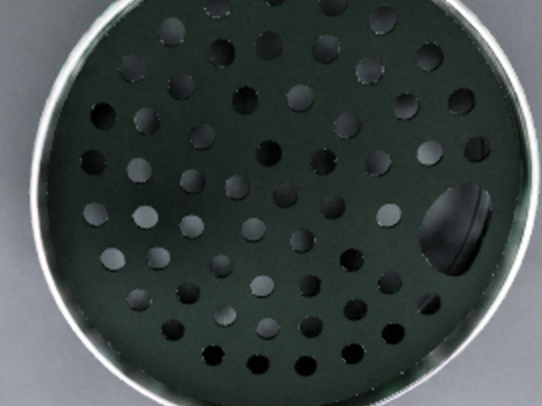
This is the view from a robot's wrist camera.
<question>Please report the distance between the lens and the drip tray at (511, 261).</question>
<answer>16.4 cm</answer>
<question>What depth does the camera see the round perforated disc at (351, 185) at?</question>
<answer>16.1 cm</answer>
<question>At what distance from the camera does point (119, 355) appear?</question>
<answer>16.9 cm</answer>
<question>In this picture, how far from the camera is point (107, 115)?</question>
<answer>16.6 cm</answer>
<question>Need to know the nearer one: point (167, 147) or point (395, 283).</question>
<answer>Point (167, 147)</answer>
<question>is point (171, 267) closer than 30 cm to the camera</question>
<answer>Yes</answer>
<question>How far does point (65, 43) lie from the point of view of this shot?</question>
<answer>18.4 cm</answer>
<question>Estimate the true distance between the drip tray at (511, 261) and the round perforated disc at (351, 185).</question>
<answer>3.2 cm</answer>
